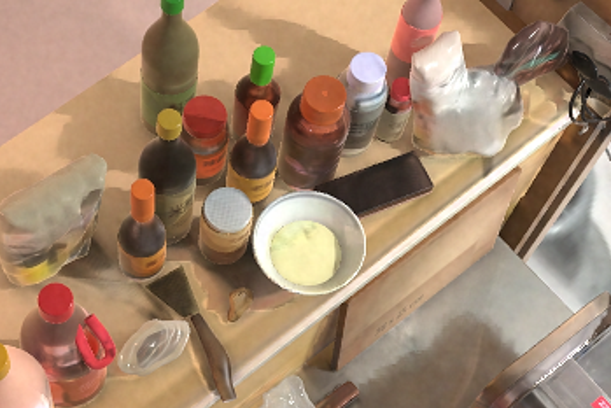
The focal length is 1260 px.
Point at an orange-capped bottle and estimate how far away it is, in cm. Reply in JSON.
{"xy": [300, 160], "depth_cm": 184.9}
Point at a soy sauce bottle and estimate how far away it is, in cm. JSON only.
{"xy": [247, 161], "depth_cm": 180.9}
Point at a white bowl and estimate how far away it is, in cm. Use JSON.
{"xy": [307, 200], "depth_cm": 185.6}
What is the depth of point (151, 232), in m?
1.742
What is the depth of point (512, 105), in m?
1.936
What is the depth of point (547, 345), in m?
1.784
